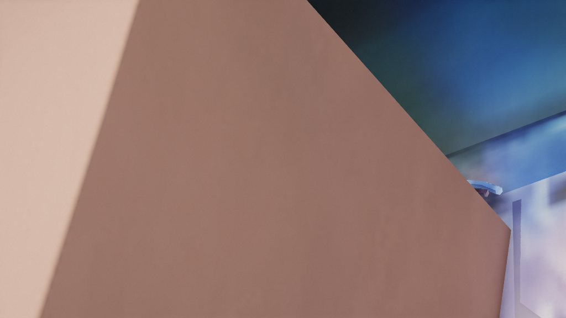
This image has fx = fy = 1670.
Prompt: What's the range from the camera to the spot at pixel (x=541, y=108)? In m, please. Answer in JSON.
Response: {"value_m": 1.047}

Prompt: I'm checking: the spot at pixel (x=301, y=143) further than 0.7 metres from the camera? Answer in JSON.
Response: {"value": true}

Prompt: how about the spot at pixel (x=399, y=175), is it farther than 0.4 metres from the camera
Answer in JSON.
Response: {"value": true}

